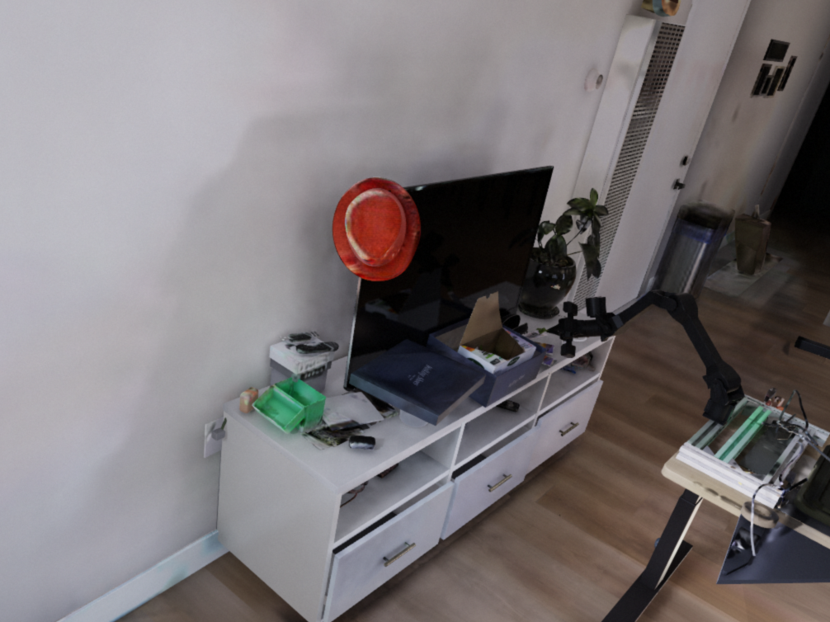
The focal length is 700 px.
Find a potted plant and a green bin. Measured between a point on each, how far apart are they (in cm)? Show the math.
Potted plant: at (553, 266), depth ≈ 269.6 cm
Green bin: at (303, 402), depth ≈ 197.1 cm
Difference in the image plane ≈ 99.4 cm
Depth difference = 269.6 - 197.1 = 72.5 cm
Distance = √(difference in the image plane² + depth difference²) = √(99.4² + 72.5²) = 123.0 cm
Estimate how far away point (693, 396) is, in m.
3.771
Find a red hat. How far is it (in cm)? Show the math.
Position in the image: (387, 218)
Edges: (376, 177), (376, 281)
Size in the image = 281 - 177 = 104 px
Physical size ≈ 26.2 cm
Distance from the camera = focal length × physical size / size in the image = 700 × 26.2 / 104 = 176.3 cm
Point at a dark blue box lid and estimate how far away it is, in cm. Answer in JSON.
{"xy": [399, 379], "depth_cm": 191.6}
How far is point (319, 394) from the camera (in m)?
1.916
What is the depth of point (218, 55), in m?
1.460
